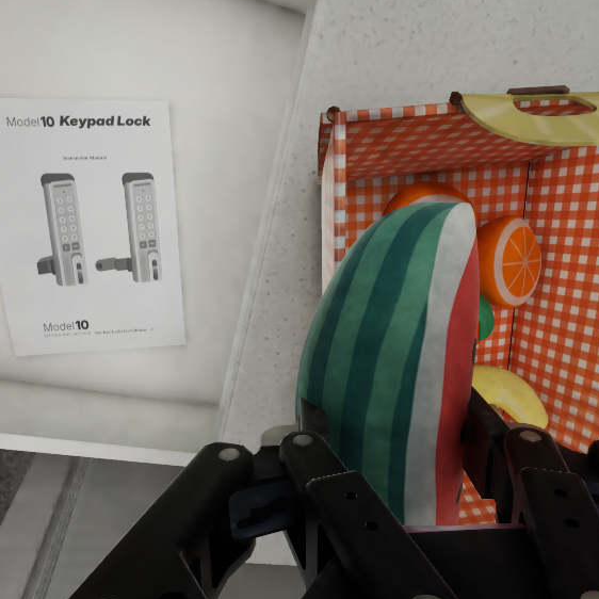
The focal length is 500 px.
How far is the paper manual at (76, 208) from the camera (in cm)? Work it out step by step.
Actual size ≈ 21.5 cm
Endpoints: (69, 99), (87, 350)
Size in the image = sqrt((87 - 69)^2 + (350 - 99)^2) = 252 px
Distance from the camera = focal length * actual size / size in the image = 500 * 21.5 / 252 = 42.7 cm
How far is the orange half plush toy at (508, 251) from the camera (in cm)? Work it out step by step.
Actual size ≈ 5.5 cm
Endpoints: (507, 215), (512, 307)
Size in the image = sqrt((512 - 507)^2 + (307 - 215)^2) = 92 px
Distance from the camera = focal length * actual size / size in the image = 500 * 5.5 / 92 = 29.9 cm
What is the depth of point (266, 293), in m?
0.31
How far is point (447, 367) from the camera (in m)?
0.14
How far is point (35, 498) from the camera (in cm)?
48.9
